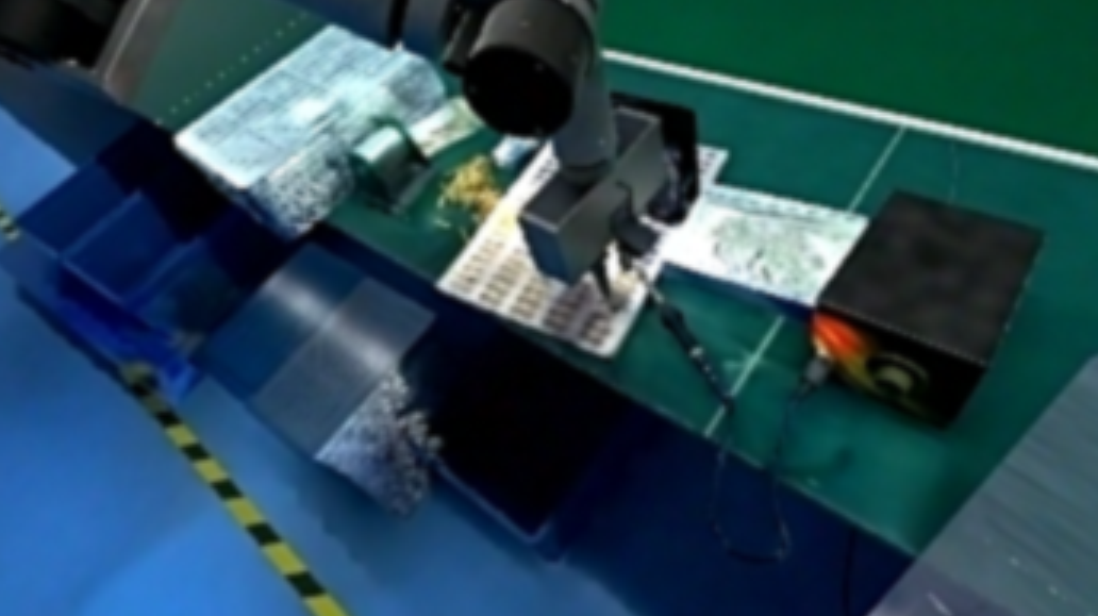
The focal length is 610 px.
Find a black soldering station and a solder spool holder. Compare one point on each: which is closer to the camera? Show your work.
Black soldering station: at (933, 263), depth ≈ 50.6 cm
Solder spool holder: at (410, 167), depth ≈ 90.8 cm
Compare the depths: 50.6 < 90.8
Closer: black soldering station
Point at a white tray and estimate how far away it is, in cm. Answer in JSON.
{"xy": [831, 237], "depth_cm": 66.1}
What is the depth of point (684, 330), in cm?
61.8
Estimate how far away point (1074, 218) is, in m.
0.610
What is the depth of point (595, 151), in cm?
46.3
